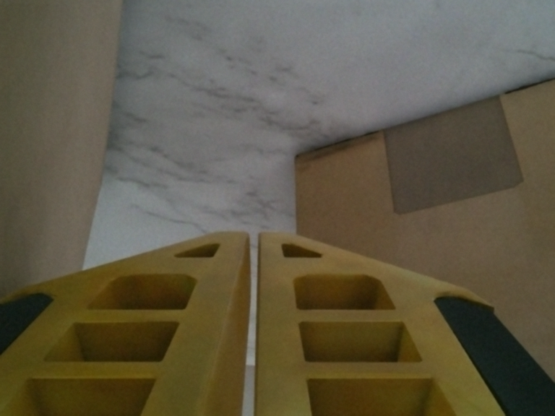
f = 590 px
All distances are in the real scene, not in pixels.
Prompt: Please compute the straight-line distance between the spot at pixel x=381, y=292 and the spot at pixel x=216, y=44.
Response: 17.1 cm

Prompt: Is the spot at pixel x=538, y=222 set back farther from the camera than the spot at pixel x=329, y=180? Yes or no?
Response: no

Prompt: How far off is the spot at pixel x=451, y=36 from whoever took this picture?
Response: 21.8 cm

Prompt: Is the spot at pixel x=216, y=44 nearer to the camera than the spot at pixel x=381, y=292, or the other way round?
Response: the spot at pixel x=381, y=292

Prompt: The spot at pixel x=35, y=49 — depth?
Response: 7.0 cm

